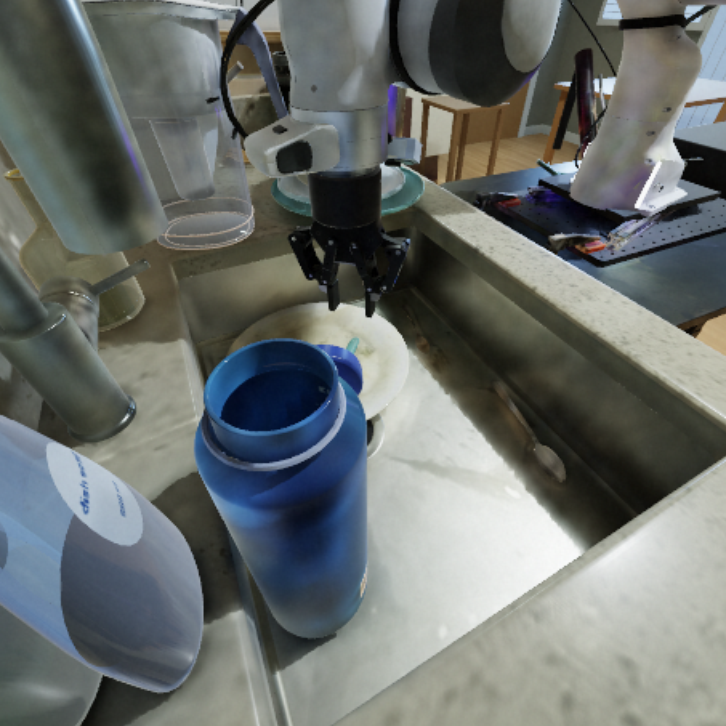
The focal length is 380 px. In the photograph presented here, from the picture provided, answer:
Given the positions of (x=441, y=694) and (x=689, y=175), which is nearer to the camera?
(x=441, y=694)

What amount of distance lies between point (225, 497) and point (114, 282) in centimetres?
25.5

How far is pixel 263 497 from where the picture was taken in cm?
18.8

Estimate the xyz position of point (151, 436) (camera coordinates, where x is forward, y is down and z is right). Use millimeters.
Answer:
(315, 59, -169)

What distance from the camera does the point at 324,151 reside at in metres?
0.319

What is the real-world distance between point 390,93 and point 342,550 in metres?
1.095

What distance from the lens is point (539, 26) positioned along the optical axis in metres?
0.251

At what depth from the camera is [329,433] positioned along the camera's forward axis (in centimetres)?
19.4

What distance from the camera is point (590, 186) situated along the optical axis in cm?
67.0

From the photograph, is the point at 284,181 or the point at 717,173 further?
the point at 717,173

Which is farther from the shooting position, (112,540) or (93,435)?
(93,435)

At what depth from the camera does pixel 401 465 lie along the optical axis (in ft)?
1.549

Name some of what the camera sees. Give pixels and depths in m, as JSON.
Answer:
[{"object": "soap bottle", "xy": [117, 605], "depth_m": 0.158}, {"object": "utensil", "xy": [545, 454], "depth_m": 0.470}, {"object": "blue water bottle", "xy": [298, 532], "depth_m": 0.209}]

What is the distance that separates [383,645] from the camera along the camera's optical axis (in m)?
0.346

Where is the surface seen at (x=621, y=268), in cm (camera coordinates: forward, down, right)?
(60.8, -15.7, 42.8)

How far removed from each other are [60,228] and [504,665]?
0.266 meters

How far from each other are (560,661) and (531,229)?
2.271 feet

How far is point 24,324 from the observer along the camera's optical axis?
0.809 feet
